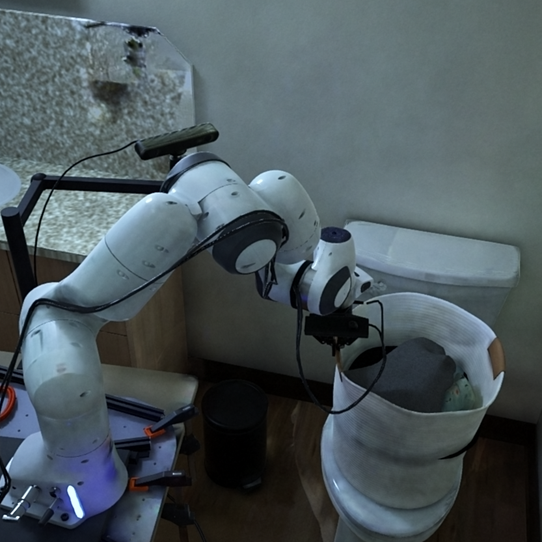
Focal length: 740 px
**How far is the spot at (x=461, y=429) from where the picture was taken? Give it in centimetres. Roughly is fine.**
161 centimetres, roughly.

**How far is the black pedal bin located at (x=237, y=442) from where the picture was taken? Give it in centimetres. Roughly is fine.**
221 centimetres, roughly.

**How far is the spot at (x=83, y=371) from where the picture was taken? Give it in centimetres. Roughly is fine.**
105 centimetres, roughly.

